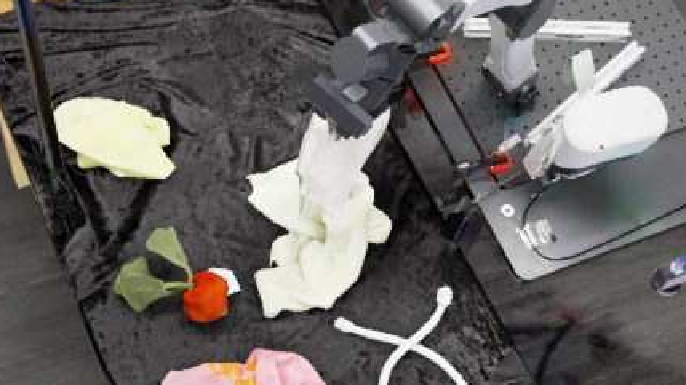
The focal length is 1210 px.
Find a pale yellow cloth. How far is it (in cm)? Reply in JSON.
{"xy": [93, 130], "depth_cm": 196.9}
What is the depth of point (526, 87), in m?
1.923
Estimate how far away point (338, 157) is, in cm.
170.8
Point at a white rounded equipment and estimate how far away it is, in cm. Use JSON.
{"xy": [629, 117], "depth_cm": 174.6}
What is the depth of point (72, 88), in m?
2.040
